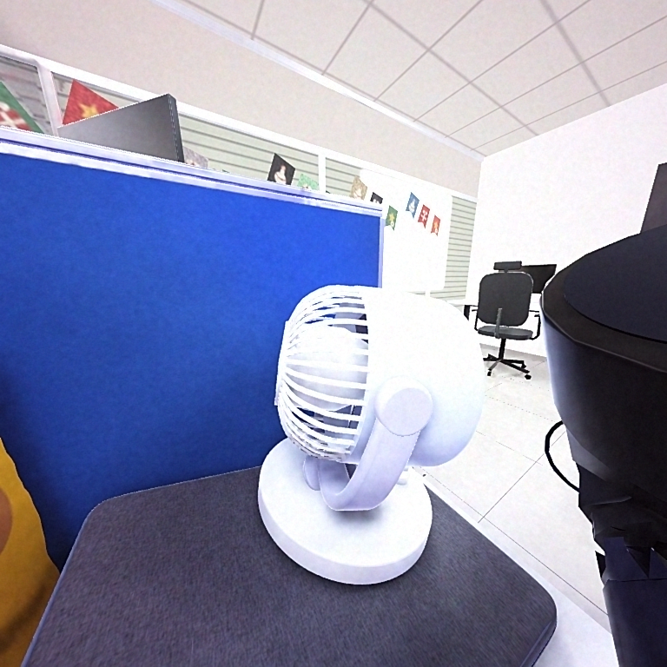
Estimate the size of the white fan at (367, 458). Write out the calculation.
True size ≈ 26.5 cm
Edge pixels: (347, 583), (396, 291)
Size in pixels = √((396 - 347)² + (583 - 291)²) = 296 px
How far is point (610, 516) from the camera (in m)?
0.07
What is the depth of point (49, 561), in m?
0.23
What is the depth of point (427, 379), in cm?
18.7
